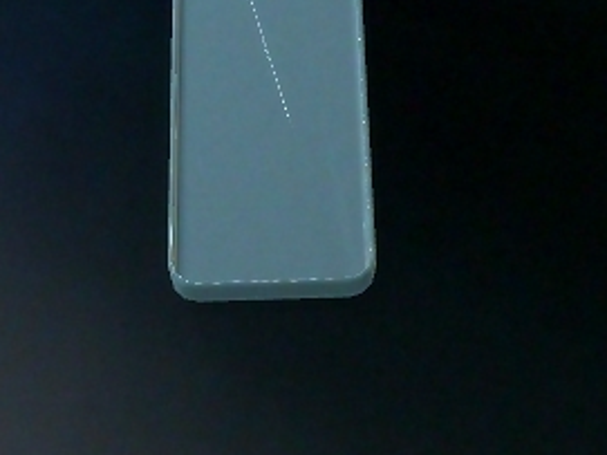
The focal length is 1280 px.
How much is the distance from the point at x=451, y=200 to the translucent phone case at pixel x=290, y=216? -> 5cm
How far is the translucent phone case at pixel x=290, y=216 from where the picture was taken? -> 38cm
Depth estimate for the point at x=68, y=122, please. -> 40cm
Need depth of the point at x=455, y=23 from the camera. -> 41cm
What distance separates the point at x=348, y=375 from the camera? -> 36cm
